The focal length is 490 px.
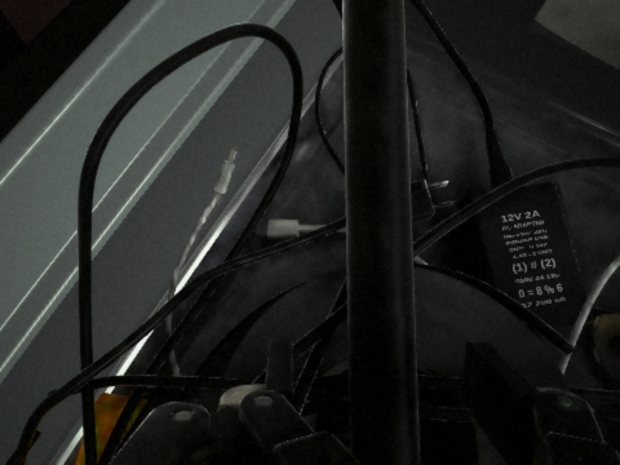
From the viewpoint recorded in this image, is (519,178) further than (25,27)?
No

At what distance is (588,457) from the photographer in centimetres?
9.2

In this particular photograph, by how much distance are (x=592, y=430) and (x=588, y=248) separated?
0.805ft

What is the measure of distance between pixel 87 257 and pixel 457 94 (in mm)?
278

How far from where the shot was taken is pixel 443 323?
0.711 ft

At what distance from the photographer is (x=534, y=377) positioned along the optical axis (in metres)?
0.205

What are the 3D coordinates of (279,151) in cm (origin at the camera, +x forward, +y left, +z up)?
(32.9, 2.1, 5.5)

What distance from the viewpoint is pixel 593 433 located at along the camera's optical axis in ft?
0.347

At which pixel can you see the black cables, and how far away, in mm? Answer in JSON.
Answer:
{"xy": [523, 220], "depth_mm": 281}

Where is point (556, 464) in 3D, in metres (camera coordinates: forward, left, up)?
(0.090, -0.043, -0.041)

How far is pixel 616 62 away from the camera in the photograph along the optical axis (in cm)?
31.0

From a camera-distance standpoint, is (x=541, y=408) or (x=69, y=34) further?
(x=69, y=34)

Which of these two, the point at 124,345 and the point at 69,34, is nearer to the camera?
the point at 124,345

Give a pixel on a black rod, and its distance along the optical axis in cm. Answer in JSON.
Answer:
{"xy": [368, 193], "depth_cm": 18.0}

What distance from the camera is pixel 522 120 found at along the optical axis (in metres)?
0.354

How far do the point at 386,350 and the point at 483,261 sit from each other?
0.128 meters

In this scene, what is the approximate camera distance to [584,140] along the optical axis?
0.352 metres

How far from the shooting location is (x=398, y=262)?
17.7cm

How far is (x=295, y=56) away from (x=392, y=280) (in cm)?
12.7
